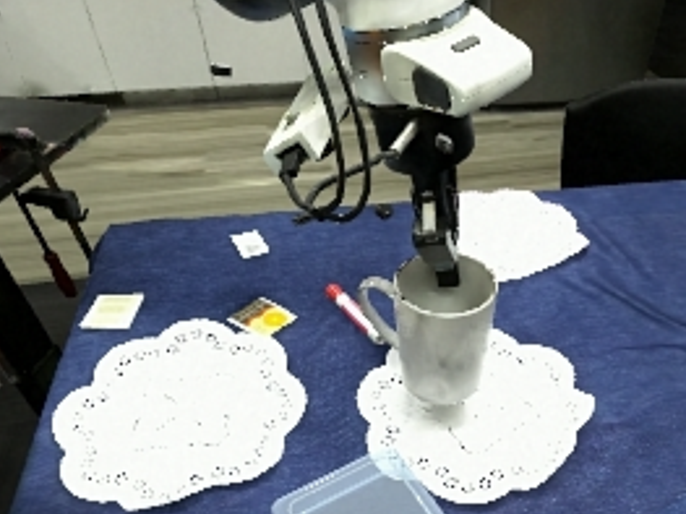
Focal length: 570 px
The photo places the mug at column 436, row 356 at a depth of 19.1 in.
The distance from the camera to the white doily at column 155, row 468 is 21.7 in.
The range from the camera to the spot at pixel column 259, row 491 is 20.4 in.
